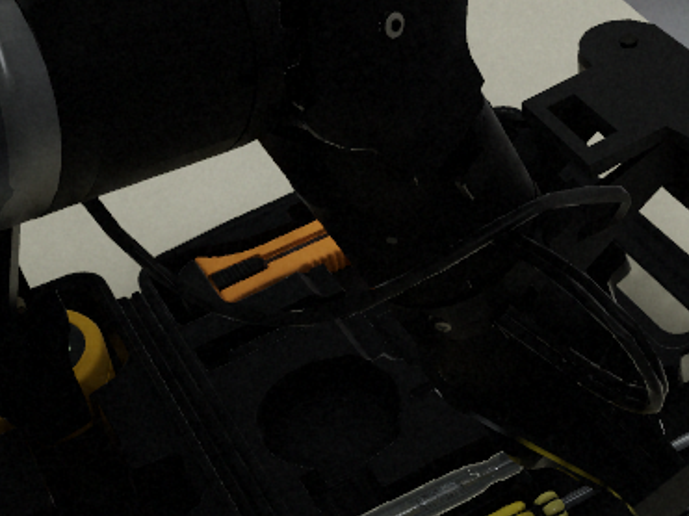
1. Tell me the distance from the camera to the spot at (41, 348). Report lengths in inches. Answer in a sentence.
It's about 20.0 in away.
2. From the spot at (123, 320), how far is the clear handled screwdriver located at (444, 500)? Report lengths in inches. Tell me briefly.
About 6.8 in, straight-line.
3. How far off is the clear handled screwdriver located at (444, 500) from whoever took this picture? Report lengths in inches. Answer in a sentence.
The depth is 19.9 in.
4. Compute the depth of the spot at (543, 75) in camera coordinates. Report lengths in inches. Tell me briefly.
About 29.9 in.
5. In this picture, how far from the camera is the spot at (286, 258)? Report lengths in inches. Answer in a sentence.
That's 24.7 in.
